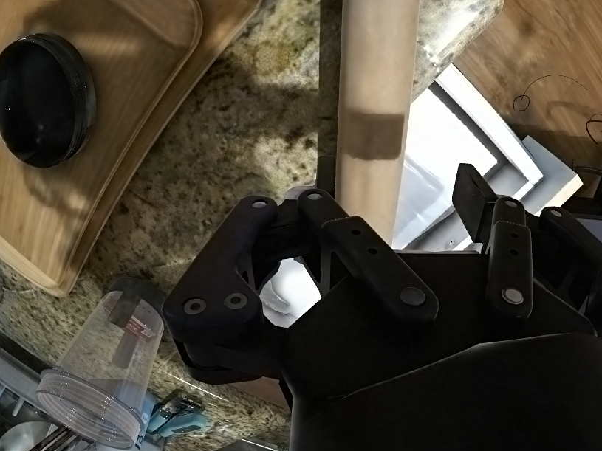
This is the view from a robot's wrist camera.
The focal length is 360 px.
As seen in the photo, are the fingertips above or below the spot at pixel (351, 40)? below
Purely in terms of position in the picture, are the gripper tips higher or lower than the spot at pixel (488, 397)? higher
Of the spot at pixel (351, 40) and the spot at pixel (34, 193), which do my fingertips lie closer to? spot at pixel (351, 40)
